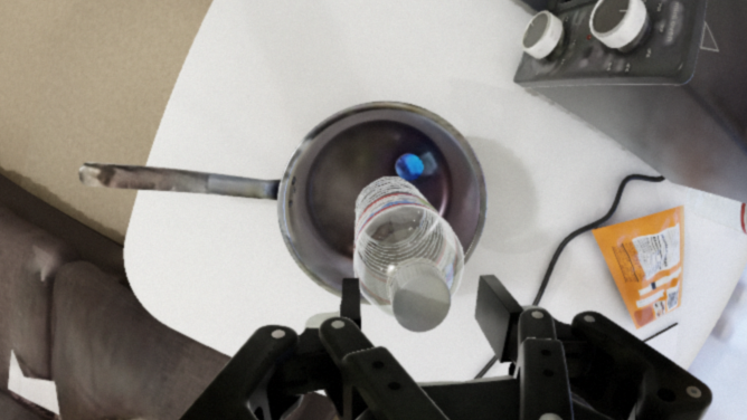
the water bottle @ column 388, row 230 alignment move from the tool axis: 0.4 in left, then 0.8 in up.
tool tip to the black power cord @ column 631, row 178: 13.3 in.
TCP lateral offset to the orange snack bag @ column 631, row 249: 11.1 in right.
